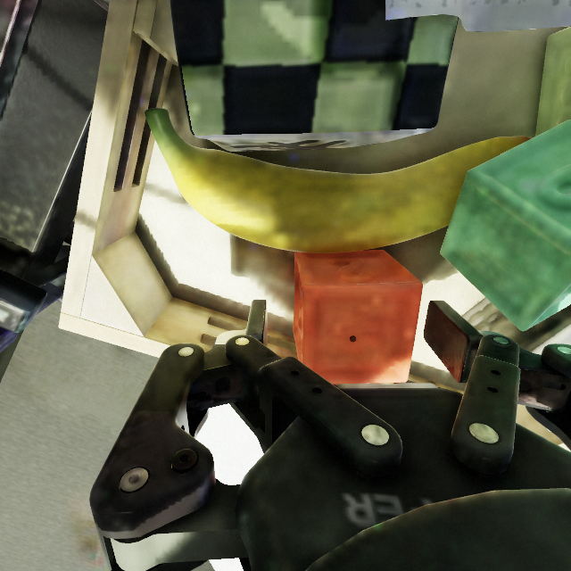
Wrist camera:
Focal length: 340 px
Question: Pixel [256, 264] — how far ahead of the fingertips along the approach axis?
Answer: Around 0.032 m

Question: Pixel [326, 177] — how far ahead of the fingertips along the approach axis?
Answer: Around 0.006 m

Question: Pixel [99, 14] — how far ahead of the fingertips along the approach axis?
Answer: Around 0.073 m

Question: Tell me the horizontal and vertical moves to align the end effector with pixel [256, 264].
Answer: 0.046 m to the left, 0.014 m up

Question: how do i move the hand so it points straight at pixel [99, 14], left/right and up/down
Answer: 0.131 m to the left, 0.146 m up

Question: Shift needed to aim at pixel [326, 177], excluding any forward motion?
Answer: 0.011 m to the left, 0.064 m up

